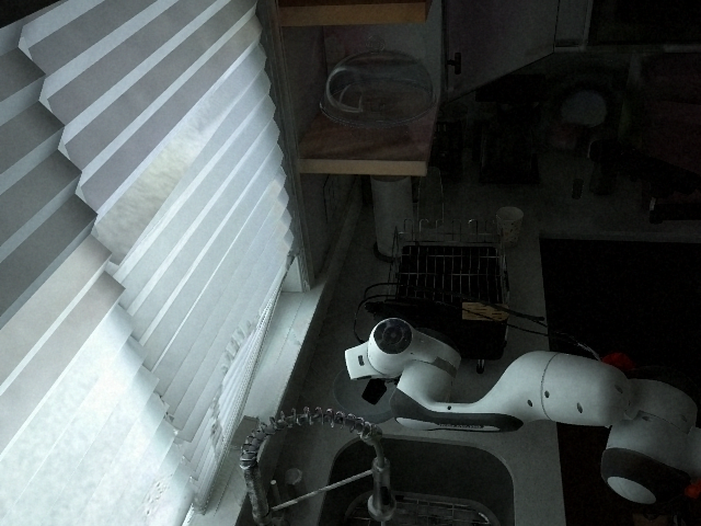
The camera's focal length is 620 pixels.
Straight-line distance, the dish rack located at column 471, row 281 to the cake dome located at column 381, row 81: 2 feet.
Judging by eye, the kitchen tap located at column 379, row 509 is 4 feet from the camera.
From the surface at column 394, row 366 to the surface at column 558, row 178 it is 5 feet.
Subtracting the depth of the dish rack located at column 471, row 281 from that of the surface at column 558, row 178 gives 2 feet.
